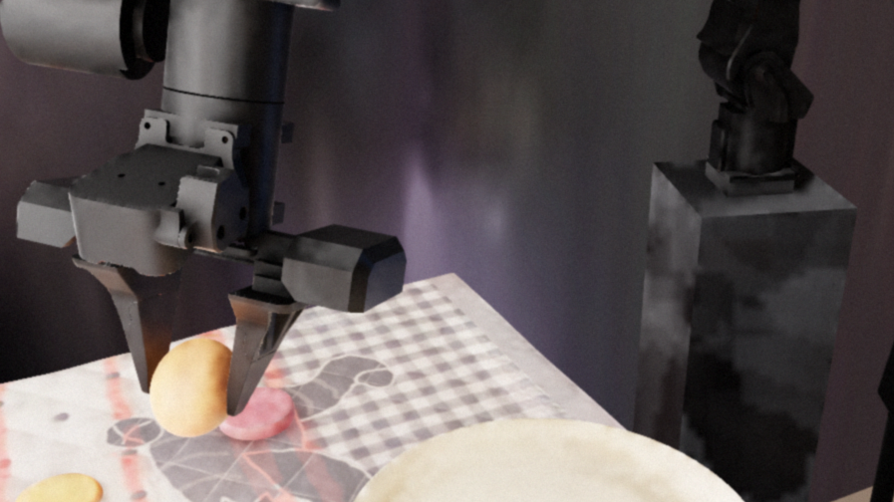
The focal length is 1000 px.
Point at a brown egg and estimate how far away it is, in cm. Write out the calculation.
Location: (195, 393)
Edge pixels: (187, 437), (192, 338)
Size in the image = √((192 − 187)² + (437 − 338)²) = 99 px
True size ≈ 5.0 cm
Distance from the camera = focal length × true size ÷ size in the image = 1000 × 5.0 ÷ 99 = 50.5 cm
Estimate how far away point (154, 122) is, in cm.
45.4
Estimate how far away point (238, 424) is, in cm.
57.7
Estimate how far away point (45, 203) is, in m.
0.481
